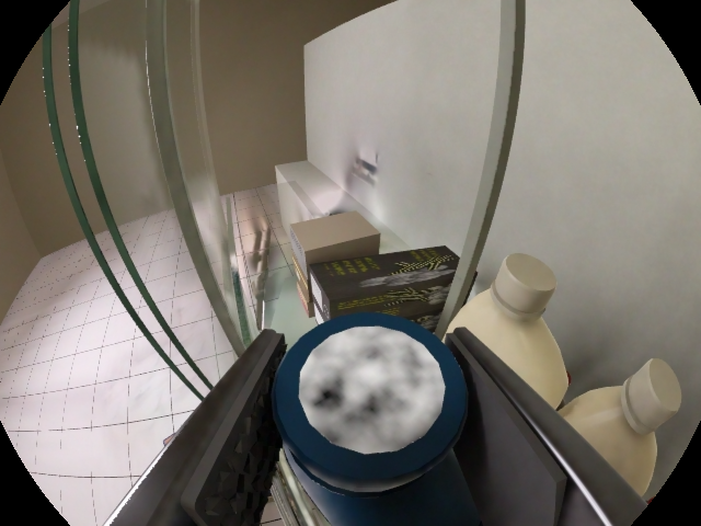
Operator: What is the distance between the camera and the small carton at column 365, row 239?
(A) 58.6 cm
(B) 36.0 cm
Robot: (B)
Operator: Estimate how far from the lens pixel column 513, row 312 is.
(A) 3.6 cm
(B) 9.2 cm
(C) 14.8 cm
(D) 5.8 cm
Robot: (C)
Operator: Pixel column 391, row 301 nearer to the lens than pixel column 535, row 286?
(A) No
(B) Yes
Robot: (A)
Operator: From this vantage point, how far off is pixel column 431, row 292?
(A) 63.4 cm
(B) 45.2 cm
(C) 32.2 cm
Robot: (C)
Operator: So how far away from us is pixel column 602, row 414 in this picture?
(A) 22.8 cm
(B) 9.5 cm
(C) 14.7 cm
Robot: (B)
